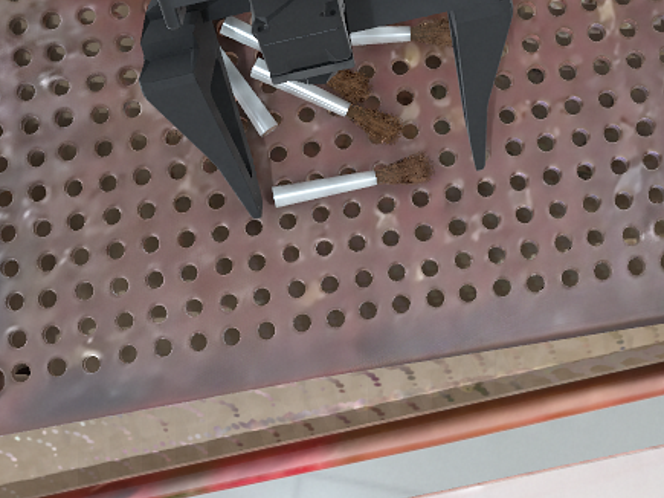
Tell me: the spot at (319, 74) or the spot at (603, 55), which is nearer the camera?
the spot at (319, 74)
Give the depth of the spot at (74, 434) relative to the camera.
602 millimetres
Depth of the spot at (652, 104) from the viewer?
553 millimetres
